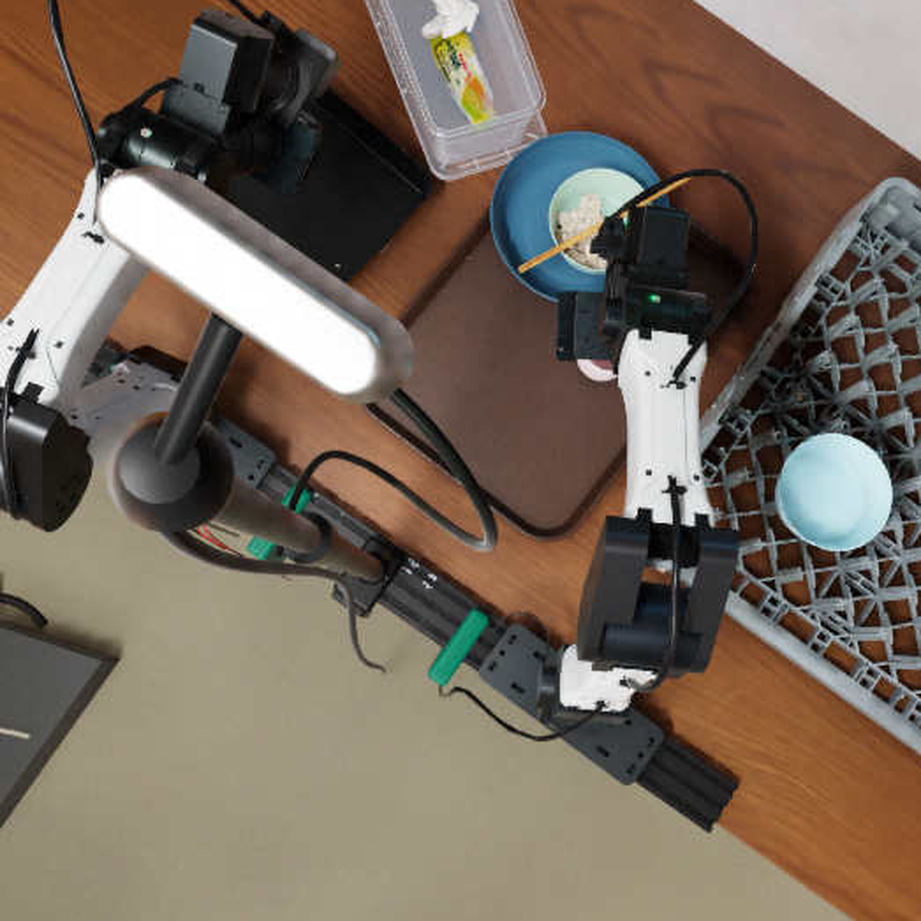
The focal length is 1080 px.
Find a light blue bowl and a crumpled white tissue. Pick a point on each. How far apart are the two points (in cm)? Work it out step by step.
Light blue bowl: pixel (842, 511), depth ≈ 113.2 cm
Crumpled white tissue: pixel (455, 9), depth ≈ 122.4 cm
Difference across the image ≈ 70.1 cm
Depth difference = 122.4 - 113.2 = 9.2 cm
Straight-line distance = √(difference across the image² + depth difference²) = √(70.1² + 9.2²) = 70.7 cm
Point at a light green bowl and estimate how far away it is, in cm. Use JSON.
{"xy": [610, 182], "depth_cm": 122.0}
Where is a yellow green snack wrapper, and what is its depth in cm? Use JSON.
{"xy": [465, 71], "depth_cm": 124.5}
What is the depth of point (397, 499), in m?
1.181
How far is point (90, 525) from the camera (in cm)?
187.2
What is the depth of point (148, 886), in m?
1.798
